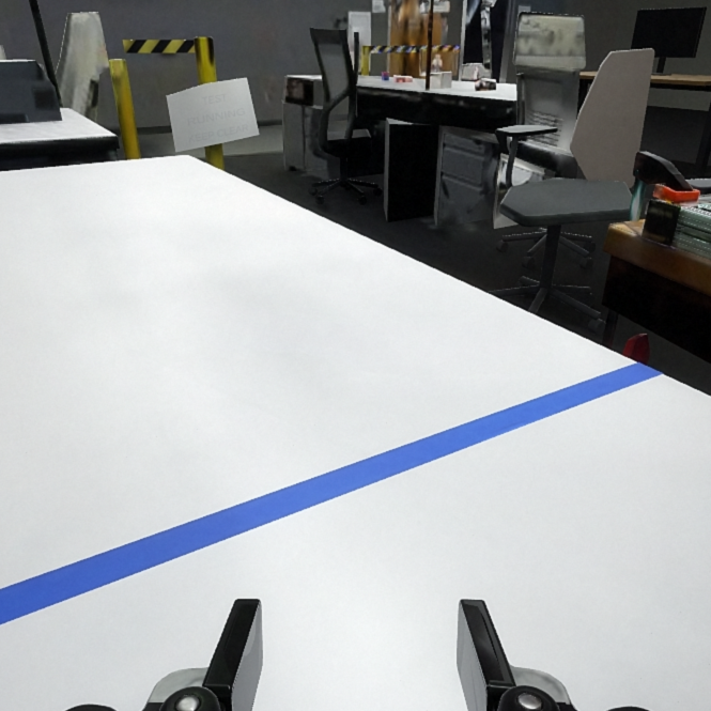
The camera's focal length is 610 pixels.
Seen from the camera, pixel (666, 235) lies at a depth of 602 mm.
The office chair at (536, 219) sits 2008 mm from the camera.
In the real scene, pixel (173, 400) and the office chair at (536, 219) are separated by 1774 mm, point to point.
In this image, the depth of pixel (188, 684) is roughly 138 mm.
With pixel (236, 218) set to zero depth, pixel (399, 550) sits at -615 mm.
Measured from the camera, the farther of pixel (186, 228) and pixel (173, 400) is pixel (186, 228).
